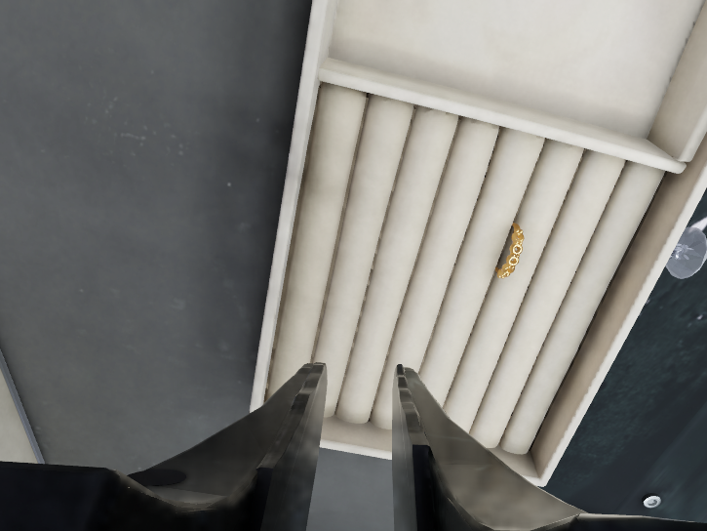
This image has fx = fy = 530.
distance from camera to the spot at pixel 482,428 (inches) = 9.2
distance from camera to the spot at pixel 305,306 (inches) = 8.2
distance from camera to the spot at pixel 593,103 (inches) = 7.2
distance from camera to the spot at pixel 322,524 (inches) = 11.3
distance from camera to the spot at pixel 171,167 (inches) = 8.0
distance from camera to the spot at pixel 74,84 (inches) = 7.5
